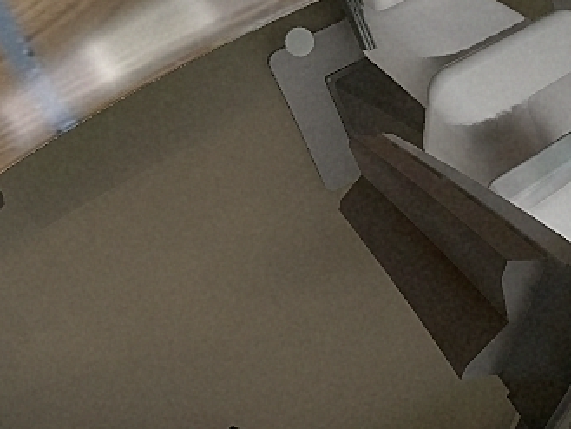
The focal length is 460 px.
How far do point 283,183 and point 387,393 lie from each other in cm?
108.7

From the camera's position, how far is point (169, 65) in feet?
0.910

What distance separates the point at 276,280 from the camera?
56.43 inches

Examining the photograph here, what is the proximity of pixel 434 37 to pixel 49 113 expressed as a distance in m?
0.586

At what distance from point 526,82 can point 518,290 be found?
0.589m

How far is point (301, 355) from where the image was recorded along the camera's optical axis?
160.3cm

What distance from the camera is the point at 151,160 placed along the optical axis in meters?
1.173

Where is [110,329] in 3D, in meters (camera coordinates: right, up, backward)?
(-0.556, -0.371, -1.370)

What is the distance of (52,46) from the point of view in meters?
0.251

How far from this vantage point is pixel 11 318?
1268 mm

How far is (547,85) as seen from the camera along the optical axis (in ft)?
1.732

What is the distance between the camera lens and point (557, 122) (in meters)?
0.492

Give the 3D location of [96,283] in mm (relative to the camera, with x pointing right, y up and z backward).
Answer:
(-564, -210, -1288)

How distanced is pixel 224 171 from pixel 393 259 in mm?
1173

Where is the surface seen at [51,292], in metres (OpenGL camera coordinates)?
(-0.710, -0.241, -1.264)

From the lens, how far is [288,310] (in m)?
1.497
